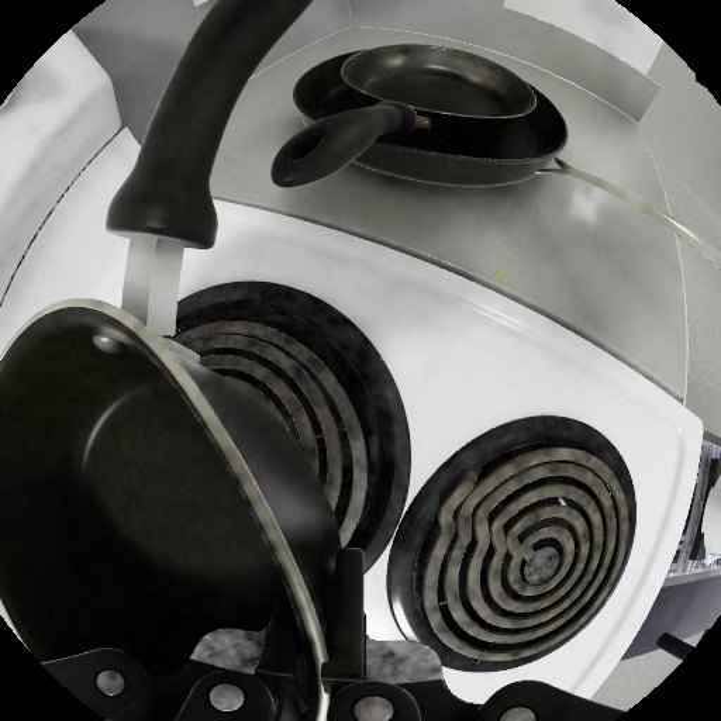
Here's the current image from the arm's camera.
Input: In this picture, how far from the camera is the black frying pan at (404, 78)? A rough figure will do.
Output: 10 in
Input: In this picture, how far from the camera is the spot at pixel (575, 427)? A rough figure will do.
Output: 6 in
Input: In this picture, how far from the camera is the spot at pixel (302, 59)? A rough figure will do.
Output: 12 in
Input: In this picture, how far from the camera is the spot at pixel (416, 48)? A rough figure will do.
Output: 9 in
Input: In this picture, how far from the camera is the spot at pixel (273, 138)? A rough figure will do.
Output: 9 in
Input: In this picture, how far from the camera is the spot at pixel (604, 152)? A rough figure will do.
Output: 9 in
